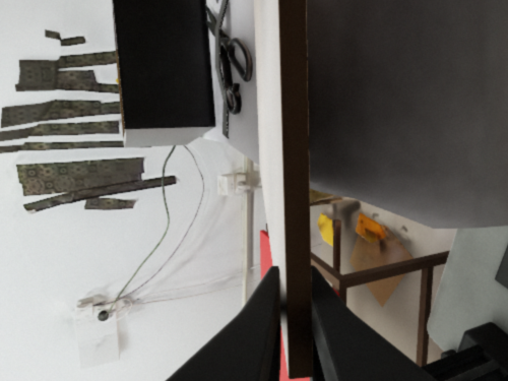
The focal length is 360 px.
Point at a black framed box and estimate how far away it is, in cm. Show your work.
Position in the image: (150, 18)
Endpoints: (116, 57), (210, 50)
Apparent size = √((210 − 116)² + (57 − 50)²) = 94 px
Physical size ≈ 15.5 cm
Depth = focal length × physical size ÷ apparent size = 360 × 15.5 ÷ 94 = 59.4 cm
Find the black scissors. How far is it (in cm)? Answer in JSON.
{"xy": [230, 51], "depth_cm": 49.9}
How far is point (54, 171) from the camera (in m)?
1.28
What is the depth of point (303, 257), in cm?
8.2
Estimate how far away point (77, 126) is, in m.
1.29
